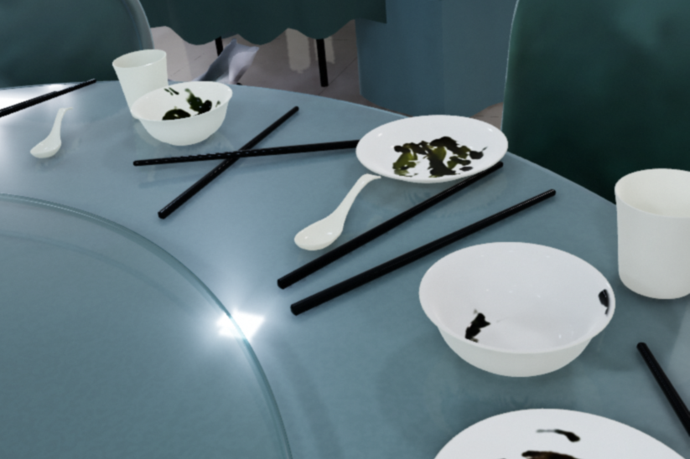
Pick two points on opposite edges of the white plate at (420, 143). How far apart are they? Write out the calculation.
Actual size ≈ 14.2 cm
Edges: (356, 153), (507, 144)
Size in the image = √((507 - 356)² + (153 - 144)²) = 151 px
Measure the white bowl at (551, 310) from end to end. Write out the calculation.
Actual size ≈ 11.2 cm
Edges: (423, 309), (614, 309)
Size in the image = 614 - 423 = 191 px
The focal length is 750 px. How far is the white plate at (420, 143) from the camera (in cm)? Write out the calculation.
Distance from the camera = focal length · actual size / size in the image = 750 · 14.2 / 151 = 70.5 cm
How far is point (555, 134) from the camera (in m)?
1.078
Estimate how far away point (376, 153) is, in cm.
75.1
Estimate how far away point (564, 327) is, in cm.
49.5
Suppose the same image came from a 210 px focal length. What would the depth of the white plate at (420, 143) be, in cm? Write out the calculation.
Distance from the camera = focal length · actual size / size in the image = 210 · 14.2 / 151 = 19.7 cm
